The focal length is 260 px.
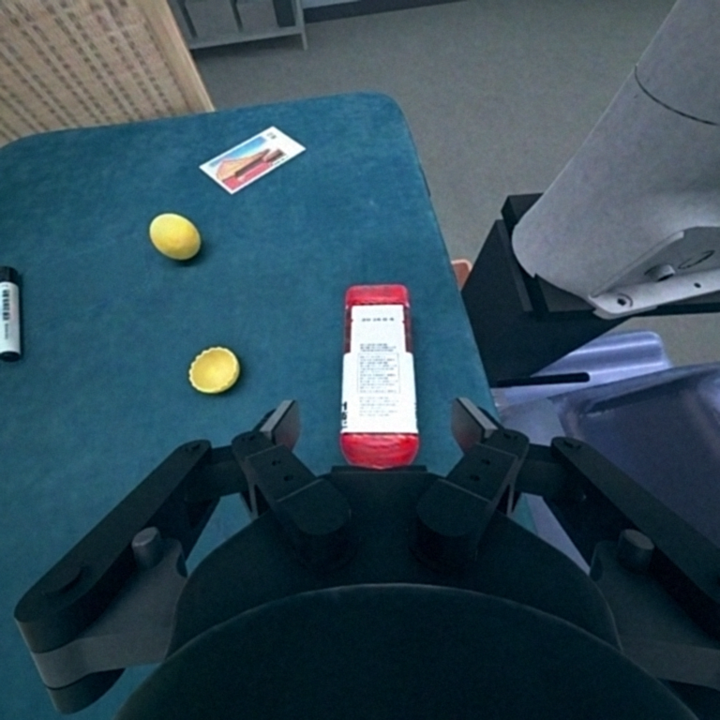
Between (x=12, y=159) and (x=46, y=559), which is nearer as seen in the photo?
(x=46, y=559)

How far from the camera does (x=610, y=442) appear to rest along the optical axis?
32.4 cm

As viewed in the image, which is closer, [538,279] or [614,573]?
[614,573]

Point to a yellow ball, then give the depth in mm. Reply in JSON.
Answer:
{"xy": [175, 230], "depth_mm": 304}

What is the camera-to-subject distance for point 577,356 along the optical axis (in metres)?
0.614

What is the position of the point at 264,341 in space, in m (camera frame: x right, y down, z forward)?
(-0.106, -0.020, 0.292)

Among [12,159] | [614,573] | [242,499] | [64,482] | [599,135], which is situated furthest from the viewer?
[12,159]

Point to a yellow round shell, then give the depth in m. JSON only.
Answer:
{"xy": [219, 377], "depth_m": 0.276}

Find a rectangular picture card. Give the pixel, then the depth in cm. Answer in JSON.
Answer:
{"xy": [253, 161], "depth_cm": 41.2}

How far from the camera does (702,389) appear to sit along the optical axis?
0.233 meters

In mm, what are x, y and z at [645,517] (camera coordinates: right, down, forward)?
(68, 37, 62)

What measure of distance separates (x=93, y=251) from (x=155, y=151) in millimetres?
218

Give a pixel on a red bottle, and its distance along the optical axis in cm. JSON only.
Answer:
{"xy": [381, 376], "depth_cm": 20.7}

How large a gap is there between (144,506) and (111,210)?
0.518 m

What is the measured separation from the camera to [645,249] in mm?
211

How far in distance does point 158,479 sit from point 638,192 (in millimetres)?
333

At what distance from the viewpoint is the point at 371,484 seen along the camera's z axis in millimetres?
77

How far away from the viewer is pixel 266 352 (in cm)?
28.6

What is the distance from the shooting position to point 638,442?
29.0 centimetres

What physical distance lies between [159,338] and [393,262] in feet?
0.946

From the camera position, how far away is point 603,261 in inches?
9.27
